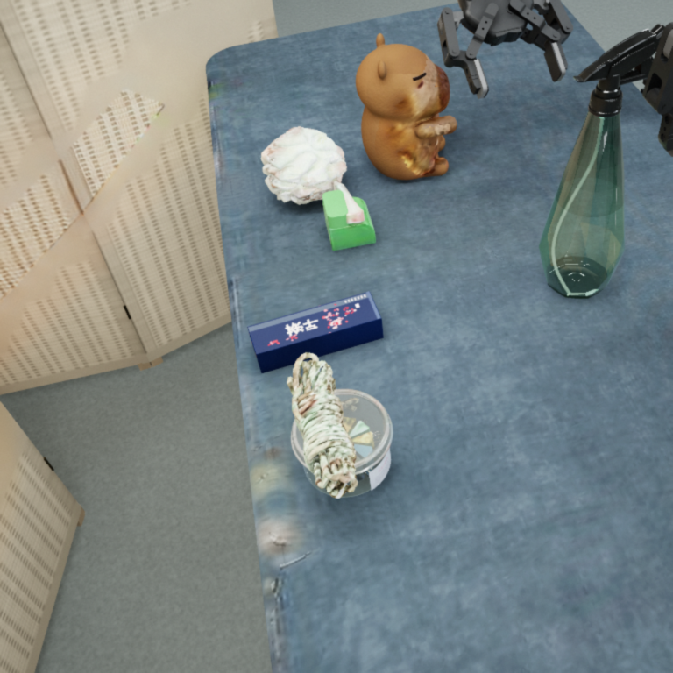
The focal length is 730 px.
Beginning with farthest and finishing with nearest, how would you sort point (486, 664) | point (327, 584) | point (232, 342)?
point (232, 342)
point (327, 584)
point (486, 664)

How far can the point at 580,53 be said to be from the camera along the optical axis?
1315 mm

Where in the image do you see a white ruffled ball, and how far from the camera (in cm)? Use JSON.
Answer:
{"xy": [298, 173], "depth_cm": 102.7}

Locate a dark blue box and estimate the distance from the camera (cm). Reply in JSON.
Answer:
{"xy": [327, 325], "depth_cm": 87.2}

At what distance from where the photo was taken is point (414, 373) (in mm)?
853

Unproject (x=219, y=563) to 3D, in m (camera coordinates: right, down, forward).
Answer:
(-0.243, 0.472, 1.526)

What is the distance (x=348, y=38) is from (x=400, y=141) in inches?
20.55

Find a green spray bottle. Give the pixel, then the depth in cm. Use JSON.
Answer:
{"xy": [585, 198], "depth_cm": 79.6}

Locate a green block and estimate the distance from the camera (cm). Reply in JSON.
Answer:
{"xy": [336, 214], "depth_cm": 98.0}

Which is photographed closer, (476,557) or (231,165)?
(476,557)

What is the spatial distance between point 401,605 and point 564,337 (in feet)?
1.23

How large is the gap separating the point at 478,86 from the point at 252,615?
3.568 feet

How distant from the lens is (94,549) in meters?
1.58

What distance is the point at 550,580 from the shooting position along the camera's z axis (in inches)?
26.33

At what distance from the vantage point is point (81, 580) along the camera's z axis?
5.038ft

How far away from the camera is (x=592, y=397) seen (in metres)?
0.80

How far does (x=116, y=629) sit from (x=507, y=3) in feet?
4.28

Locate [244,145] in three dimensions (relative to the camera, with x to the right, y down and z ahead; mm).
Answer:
(-155, -321, 1233)

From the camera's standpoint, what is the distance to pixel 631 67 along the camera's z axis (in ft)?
2.35

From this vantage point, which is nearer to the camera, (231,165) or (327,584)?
(327,584)

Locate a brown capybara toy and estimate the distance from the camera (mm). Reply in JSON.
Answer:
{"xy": [406, 80], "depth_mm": 995}

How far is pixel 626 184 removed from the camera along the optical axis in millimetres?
1046
